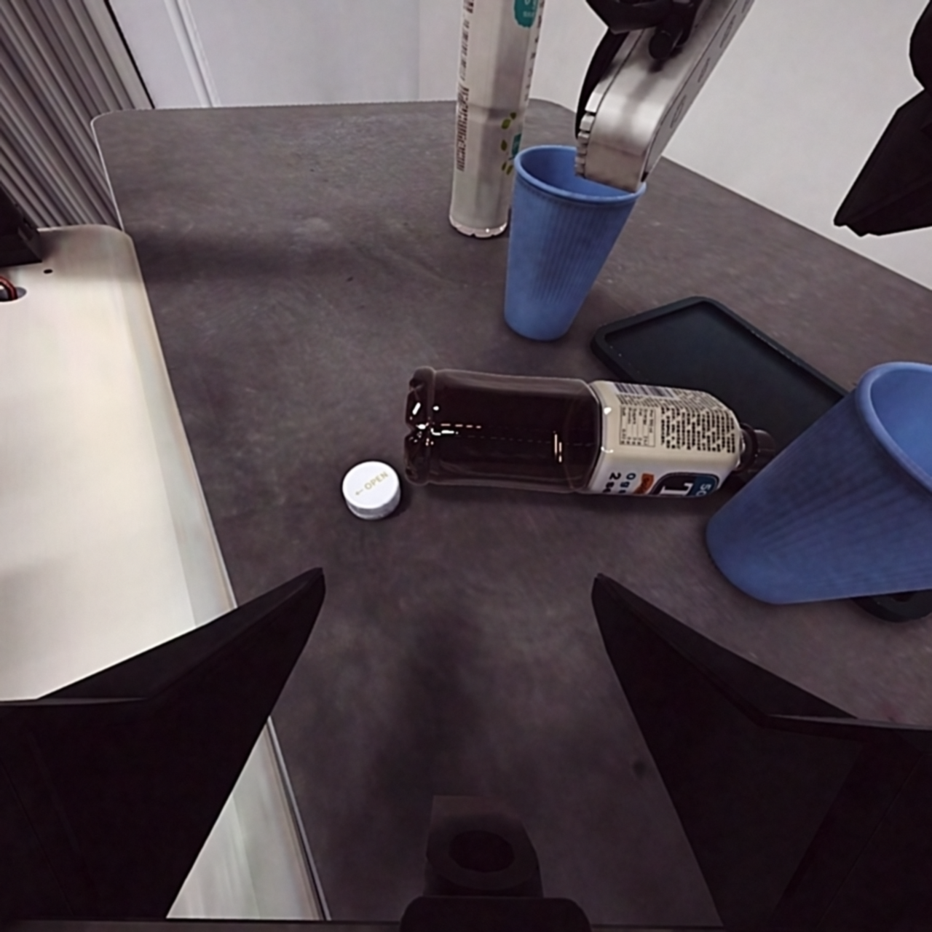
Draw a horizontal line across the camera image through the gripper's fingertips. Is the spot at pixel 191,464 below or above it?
above

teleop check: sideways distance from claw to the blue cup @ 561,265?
right: 6.9 cm

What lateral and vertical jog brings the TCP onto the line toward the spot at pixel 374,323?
left: 6.8 cm, up: 9.2 cm

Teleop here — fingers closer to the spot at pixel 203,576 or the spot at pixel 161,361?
the spot at pixel 203,576

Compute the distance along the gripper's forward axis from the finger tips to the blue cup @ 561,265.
17.1 cm

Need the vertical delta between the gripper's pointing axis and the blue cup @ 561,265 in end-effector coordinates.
up: 12.5 cm

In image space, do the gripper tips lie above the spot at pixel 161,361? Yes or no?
no

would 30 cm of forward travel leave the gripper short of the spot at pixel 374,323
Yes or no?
no

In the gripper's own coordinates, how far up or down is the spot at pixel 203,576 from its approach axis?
down: 3.2 cm

